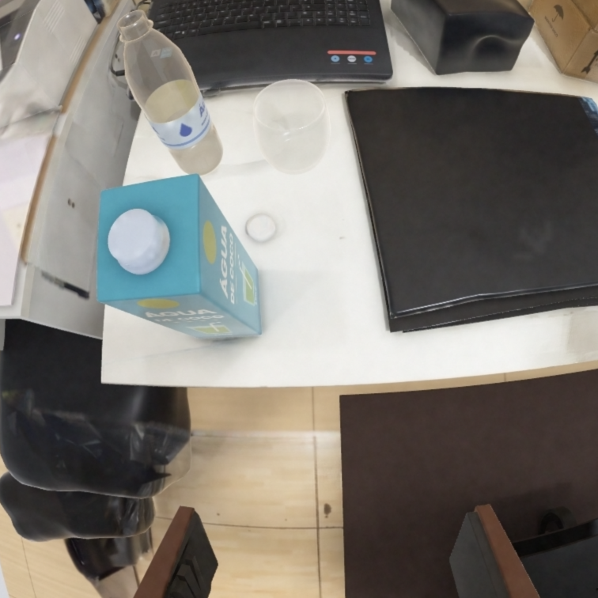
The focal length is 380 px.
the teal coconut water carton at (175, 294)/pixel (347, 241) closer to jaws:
The teal coconut water carton at (175, 294)
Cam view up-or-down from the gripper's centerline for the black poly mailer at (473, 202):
Up
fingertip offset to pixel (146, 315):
13.7 centimeters to the left, then 0.5 centimeters up, then 17.4 centimeters forward
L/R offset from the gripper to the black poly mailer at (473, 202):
17.0 centimeters to the right
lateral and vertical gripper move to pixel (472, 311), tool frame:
15.6 centimeters to the right, then 3.9 centimeters down
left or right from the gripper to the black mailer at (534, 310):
Right
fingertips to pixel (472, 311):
34.6 centimeters
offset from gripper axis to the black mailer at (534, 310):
23.9 centimeters to the right, then 4.1 centimeters down
